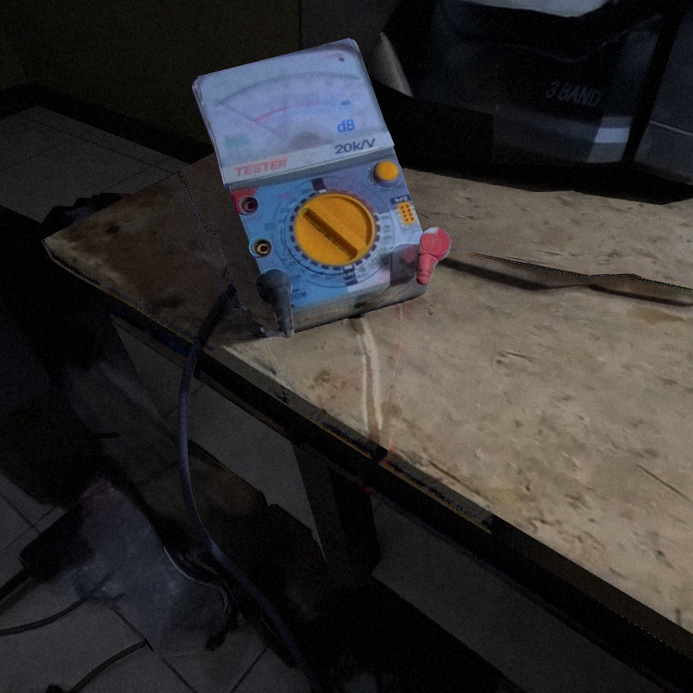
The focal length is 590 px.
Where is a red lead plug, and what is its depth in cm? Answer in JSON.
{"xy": [436, 239], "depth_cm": 26.4}
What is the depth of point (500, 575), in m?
0.255
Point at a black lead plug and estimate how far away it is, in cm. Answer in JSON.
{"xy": [276, 285], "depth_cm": 24.5}
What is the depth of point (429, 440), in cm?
23.4
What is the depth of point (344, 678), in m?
0.684
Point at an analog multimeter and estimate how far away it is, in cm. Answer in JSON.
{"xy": [300, 185], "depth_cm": 28.5}
